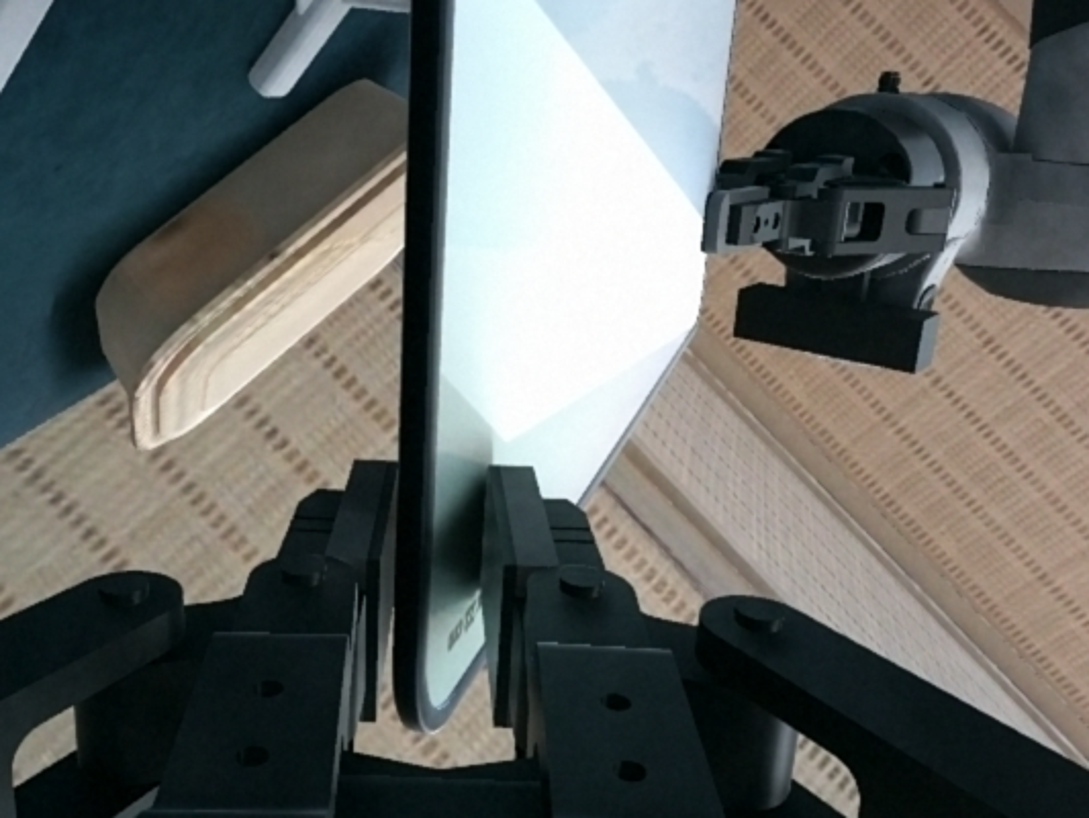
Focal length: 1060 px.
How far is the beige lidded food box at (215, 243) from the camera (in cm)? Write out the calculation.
Physical size ≈ 15.2 cm
Edge pixels: (102, 348), (385, 88)
Size in the image = √((385 - 102)² + (348 - 88)²) = 384 px
Depth = focal length · physical size / size in the image = 1060 · 15.2 / 384 = 42.0 cm
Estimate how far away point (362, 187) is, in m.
0.395
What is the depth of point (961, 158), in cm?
47.9
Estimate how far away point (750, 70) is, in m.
1.100
